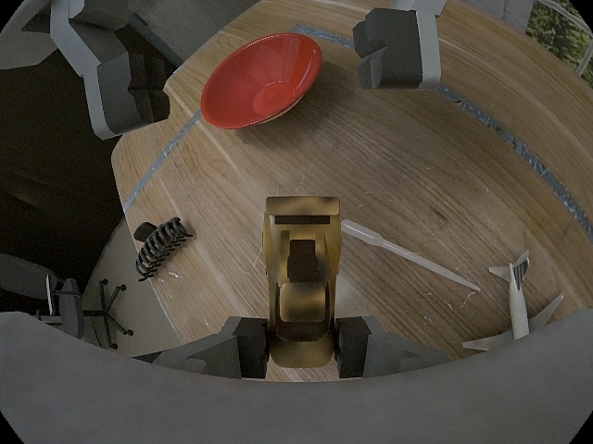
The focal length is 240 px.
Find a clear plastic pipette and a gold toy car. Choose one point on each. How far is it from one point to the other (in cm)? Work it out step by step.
Clear plastic pipette: at (350, 229), depth ≈ 22.0 cm
Gold toy car: at (304, 298), depth ≈ 6.8 cm
Gap across the image ≈ 5.0 cm
Depth gap = 22.0 − 6.8 = 15.2 cm
Total distance = √(gap across the image² + depth gap²) = √(5.0² + 15.2²) = 16.0 cm
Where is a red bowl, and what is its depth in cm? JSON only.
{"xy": [247, 91], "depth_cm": 30.4}
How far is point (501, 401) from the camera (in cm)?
2.1
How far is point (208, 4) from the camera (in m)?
1.069
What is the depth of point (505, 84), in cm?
19.5
